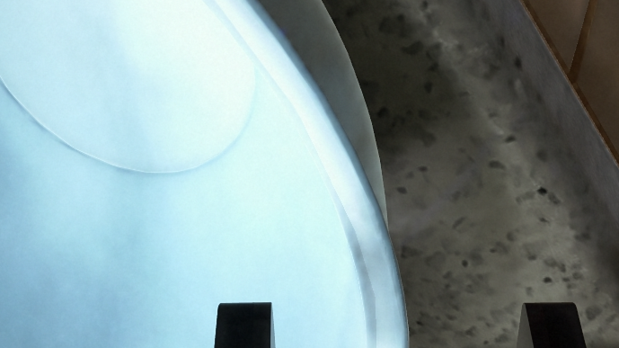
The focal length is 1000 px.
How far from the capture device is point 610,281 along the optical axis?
0.755 feet

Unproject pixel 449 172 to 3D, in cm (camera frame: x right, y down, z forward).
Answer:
(3.2, 0.0, 22.6)

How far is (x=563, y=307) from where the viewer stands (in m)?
0.135

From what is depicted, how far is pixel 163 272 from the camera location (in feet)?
0.821

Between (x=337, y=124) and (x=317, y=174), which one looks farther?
(x=317, y=174)

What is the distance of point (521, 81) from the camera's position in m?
0.213

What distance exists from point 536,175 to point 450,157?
0.064ft

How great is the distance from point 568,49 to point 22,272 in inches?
7.51

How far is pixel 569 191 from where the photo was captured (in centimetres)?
22.1

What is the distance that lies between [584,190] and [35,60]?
13.4 cm

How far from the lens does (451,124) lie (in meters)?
0.219

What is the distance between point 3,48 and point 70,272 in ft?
0.194

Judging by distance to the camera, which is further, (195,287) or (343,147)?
(195,287)

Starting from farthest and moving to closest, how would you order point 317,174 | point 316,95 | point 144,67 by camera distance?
1. point 144,67
2. point 317,174
3. point 316,95

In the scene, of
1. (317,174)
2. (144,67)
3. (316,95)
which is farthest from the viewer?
(144,67)

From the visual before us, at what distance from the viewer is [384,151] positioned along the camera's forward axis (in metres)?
0.229

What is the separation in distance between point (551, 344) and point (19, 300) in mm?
166

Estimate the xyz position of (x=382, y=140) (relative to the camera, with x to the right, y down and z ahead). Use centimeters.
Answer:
(1.7, -0.8, 22.8)

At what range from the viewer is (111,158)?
255mm

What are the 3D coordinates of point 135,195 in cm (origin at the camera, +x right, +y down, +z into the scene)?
(-4.4, 0.5, 25.5)

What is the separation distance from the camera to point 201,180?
0.245 m

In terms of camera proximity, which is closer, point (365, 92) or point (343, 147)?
point (343, 147)
